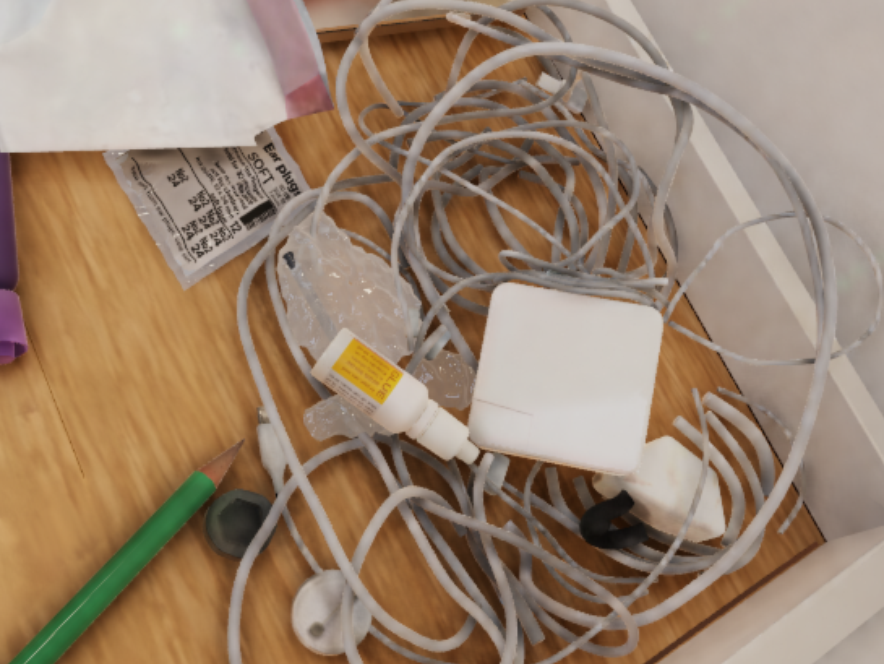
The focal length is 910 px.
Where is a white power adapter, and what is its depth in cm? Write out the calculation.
Pixel: (534, 353)
Opposite edges: (478, 363), (651, 394)
Span in pixels = √((651 − 478)² + (394 − 363)²) = 176 px
Physical span ≈ 7.3 cm
Depth = focal length × physical span / span in pixels = 910 × 7.3 / 176 = 37.7 cm
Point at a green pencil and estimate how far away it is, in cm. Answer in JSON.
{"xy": [163, 530], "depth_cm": 32.7}
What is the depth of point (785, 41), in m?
0.432
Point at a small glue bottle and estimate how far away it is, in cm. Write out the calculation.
Pixel: (394, 401)
Opposite edges: (326, 349), (428, 423)
Span in pixels = √((428 − 326)² + (423 − 349)²) = 126 px
Physical span ≈ 5.0 cm
Depth = focal length × physical span / span in pixels = 910 × 5.0 / 126 = 36.1 cm
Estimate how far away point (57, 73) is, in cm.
37.2
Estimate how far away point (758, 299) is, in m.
0.463
